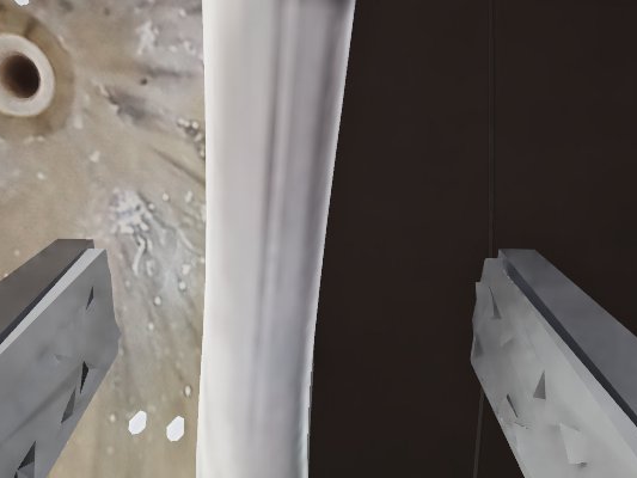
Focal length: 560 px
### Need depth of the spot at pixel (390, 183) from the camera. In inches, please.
Roughly 4.1 inches.

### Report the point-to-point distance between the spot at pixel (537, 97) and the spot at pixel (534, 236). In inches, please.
The distance is about 1.0 inches.

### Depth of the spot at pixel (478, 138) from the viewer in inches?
It's about 4.0 inches away.

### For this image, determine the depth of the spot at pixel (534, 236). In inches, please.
Roughly 4.3 inches.

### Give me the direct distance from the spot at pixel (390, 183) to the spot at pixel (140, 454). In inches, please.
That's roughly 8.6 inches.

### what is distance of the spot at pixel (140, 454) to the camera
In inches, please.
Approximately 10.4 inches.

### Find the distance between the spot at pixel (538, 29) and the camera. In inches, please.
Approximately 3.7 inches.

